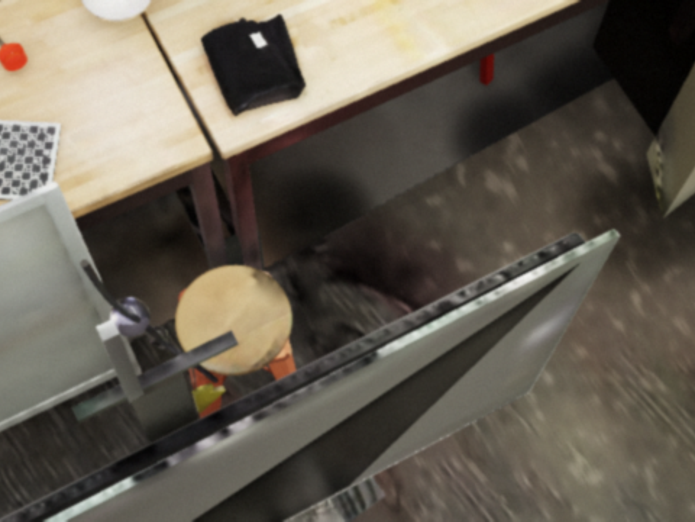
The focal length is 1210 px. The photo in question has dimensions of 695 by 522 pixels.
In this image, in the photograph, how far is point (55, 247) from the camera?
2.529m

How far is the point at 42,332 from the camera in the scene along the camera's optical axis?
2839 millimetres

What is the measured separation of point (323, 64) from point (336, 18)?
0.446 ft

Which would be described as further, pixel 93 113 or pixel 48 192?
pixel 93 113

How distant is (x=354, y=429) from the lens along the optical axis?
2213 millimetres

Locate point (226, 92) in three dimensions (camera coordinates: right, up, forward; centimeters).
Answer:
(-28.2, 39.4, 283.5)

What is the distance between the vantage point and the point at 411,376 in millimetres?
2080

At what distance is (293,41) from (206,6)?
0.767ft

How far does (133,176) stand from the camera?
2785 millimetres

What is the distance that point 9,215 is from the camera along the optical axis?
2323 millimetres

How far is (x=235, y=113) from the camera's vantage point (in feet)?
9.258

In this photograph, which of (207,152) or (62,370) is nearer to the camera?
(207,152)

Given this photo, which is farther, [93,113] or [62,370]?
[62,370]

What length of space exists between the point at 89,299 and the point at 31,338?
16.9cm

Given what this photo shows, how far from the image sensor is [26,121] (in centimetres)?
283.4

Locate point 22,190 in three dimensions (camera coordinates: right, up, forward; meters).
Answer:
(-0.734, 0.159, 2.757)

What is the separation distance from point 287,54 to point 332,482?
3.345 feet
